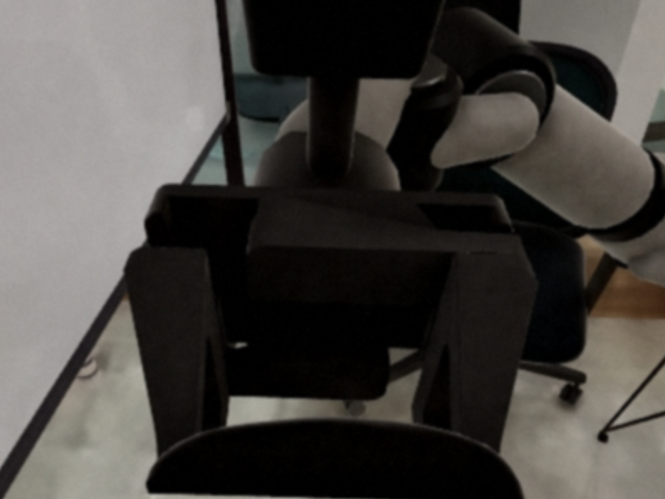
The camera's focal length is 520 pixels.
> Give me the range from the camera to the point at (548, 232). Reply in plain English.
Estimated at 1387mm.
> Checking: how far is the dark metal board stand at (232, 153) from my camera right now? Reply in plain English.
Around 1111mm.
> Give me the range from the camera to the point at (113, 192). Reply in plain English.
It's about 543mm away.
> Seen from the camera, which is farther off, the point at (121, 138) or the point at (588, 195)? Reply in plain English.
Looks like the point at (121, 138).
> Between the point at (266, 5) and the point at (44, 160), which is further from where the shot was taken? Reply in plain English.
The farther one is the point at (44, 160).
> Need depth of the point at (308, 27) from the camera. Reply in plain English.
About 113mm.
